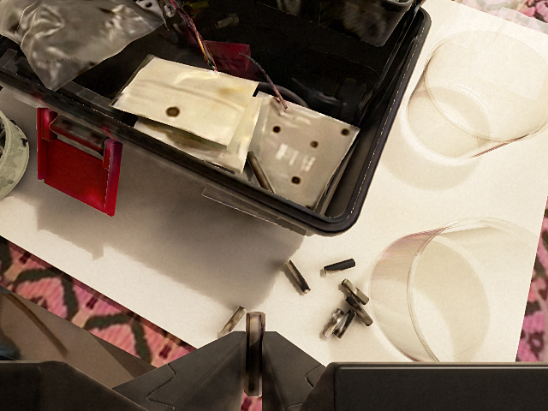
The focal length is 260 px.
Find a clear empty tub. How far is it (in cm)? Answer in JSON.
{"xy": [483, 94], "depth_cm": 23.4}
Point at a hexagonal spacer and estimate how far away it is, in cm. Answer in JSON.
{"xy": [346, 285], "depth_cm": 18.9}
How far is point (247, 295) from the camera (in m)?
0.192
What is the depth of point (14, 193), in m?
0.213
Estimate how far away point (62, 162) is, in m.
0.162
